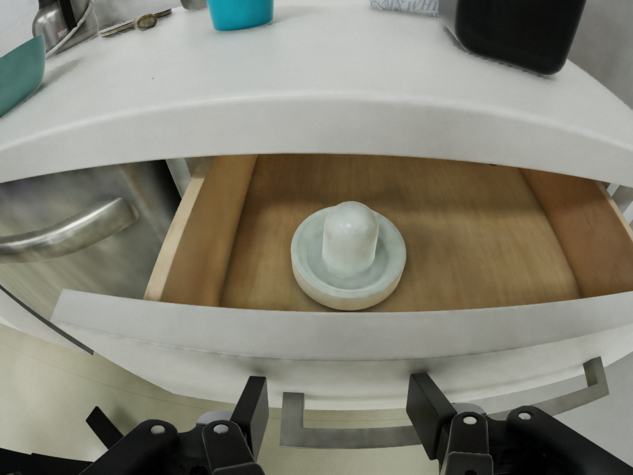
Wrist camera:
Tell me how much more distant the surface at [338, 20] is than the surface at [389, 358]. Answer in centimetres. 16.2 cm farther.
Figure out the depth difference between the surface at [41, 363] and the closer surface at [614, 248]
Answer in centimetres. Around 61.1 cm, I think.
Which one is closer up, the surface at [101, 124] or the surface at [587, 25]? Should be the surface at [101, 124].
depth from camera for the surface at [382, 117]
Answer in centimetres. 14.6 cm, roughly.
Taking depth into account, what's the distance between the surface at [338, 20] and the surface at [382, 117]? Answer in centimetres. roughly 20.0 cm
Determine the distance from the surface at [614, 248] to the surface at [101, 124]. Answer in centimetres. 42.7 cm or so.
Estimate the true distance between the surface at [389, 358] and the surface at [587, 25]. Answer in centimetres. The distance is about 47.8 cm.
